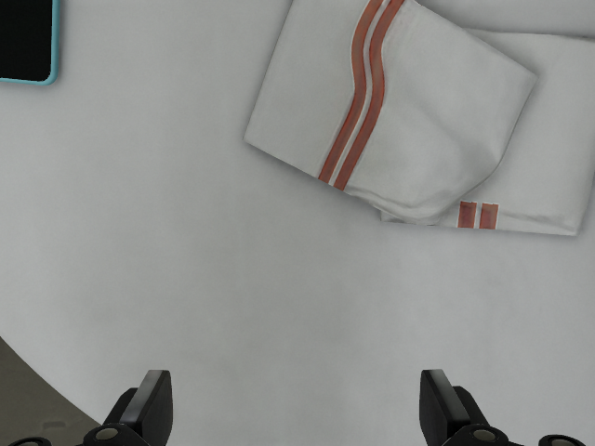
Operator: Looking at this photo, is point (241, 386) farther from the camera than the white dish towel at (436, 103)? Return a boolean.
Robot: true
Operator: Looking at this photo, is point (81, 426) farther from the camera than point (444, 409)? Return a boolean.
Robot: true
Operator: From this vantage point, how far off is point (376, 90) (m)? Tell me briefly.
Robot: Its depth is about 0.425 meters.
